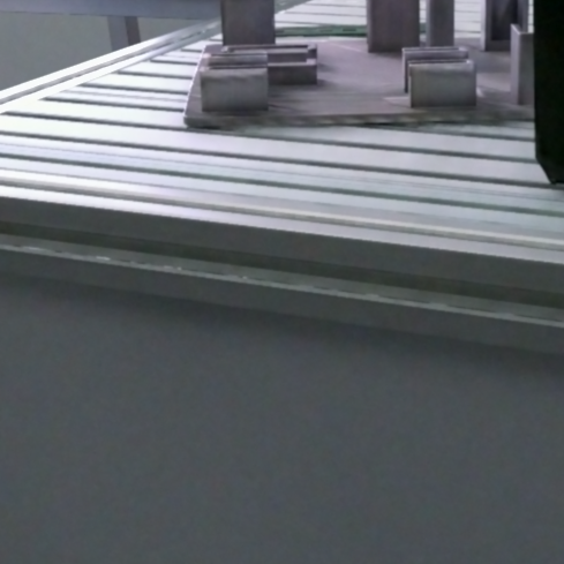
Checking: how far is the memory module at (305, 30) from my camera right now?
42.9 inches

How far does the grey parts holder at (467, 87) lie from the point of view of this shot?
32.6 inches

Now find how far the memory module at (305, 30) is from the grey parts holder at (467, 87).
11.1 inches

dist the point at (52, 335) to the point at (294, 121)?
7.1 inches

